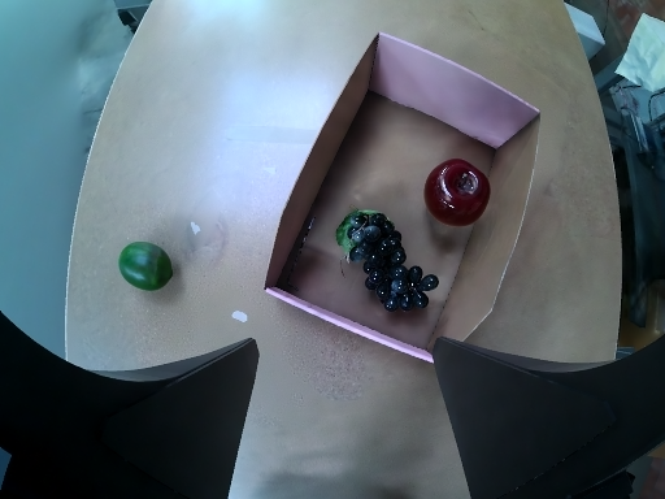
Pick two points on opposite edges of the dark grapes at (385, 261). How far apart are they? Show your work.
Actual span ≈ 13.9 cm
Edge pixels: (345, 218), (426, 306)
Span in pixels = sqrt((426 - 345)^2 + (306 - 218)^2) = 120 px
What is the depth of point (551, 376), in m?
0.053
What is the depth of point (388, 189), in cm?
39.3
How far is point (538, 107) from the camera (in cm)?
41.7
